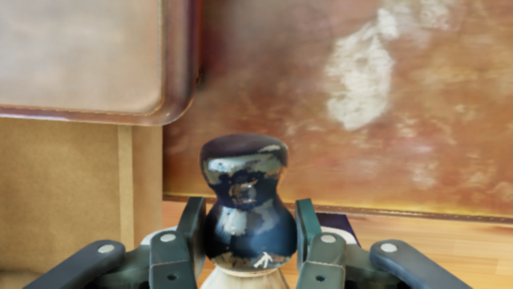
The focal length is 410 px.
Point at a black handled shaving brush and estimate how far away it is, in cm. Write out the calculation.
Location: (262, 227)
Opposite edges: (209, 211), (289, 210)
Size in the image = √((289 - 209)² + (211 - 210)²) = 80 px
Real size ≈ 3.3 cm
Depth = focal length × real size / size in the image = 410 × 3.3 / 80 = 16.9 cm
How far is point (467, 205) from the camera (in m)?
0.340
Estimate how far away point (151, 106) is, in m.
0.198
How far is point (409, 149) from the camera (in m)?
0.328
